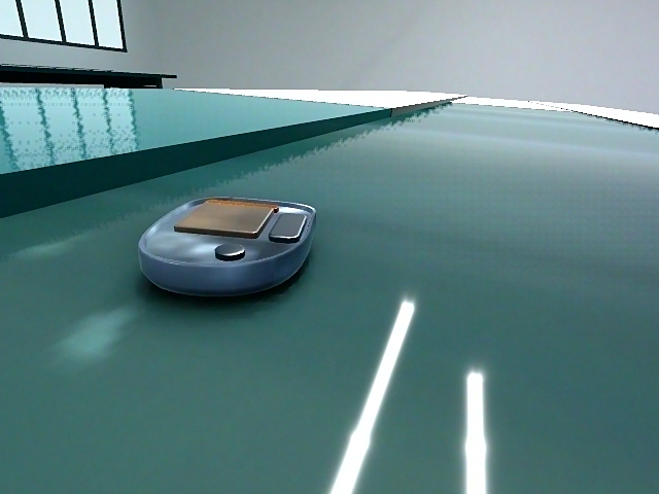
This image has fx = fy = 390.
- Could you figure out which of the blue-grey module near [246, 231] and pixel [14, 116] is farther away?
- Pixel [14, 116]
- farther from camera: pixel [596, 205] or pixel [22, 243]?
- Pixel [596, 205]
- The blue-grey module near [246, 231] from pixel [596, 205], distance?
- Approx. 149 millimetres
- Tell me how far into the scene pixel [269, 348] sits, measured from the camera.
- Approx. 62 millimetres
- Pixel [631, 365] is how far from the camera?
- Approx. 64 millimetres
